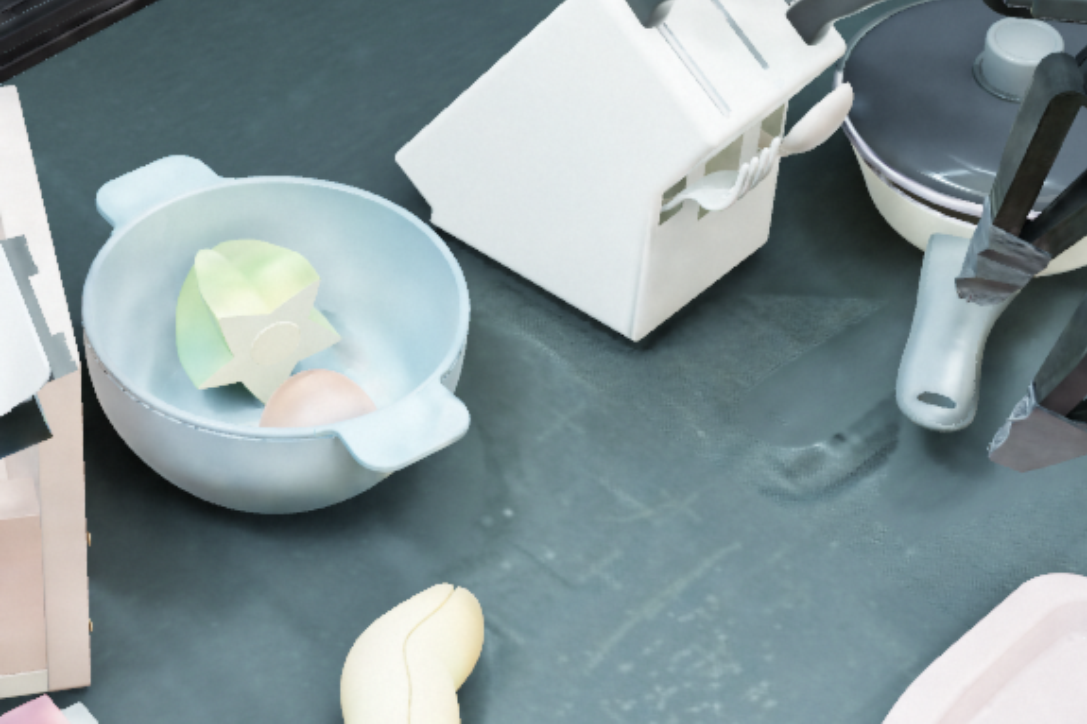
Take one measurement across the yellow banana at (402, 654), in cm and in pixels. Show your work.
True size ≈ 4.0 cm
Endpoints: (350, 654), (479, 654)
Apparent size = 479 − 350 = 129 px
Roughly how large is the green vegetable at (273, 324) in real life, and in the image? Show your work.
True size ≈ 5.3 cm
Endpoints: (177, 303), (340, 340)
Apparent size = √((340 − 177)² + (340 − 303)²) = 167 px
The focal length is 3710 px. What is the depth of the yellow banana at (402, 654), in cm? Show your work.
Distance = focal length × true size ÷ apparent size = 3710 × 4.0 ÷ 129 = 115.0 cm
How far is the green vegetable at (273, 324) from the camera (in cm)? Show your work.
Distance = focal length × true size ÷ apparent size = 3710 × 5.3 ÷ 167 = 117.7 cm
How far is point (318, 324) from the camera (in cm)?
117.4
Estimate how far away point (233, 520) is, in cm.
114.9
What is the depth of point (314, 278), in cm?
116.3
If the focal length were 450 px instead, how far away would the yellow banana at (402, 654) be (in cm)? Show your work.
Distance = focal length × true size ÷ apparent size = 450 × 4.0 ÷ 129 = 14.0 cm
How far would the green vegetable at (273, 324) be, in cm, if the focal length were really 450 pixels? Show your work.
Distance = focal length × true size ÷ apparent size = 450 × 5.3 ÷ 167 = 14.3 cm
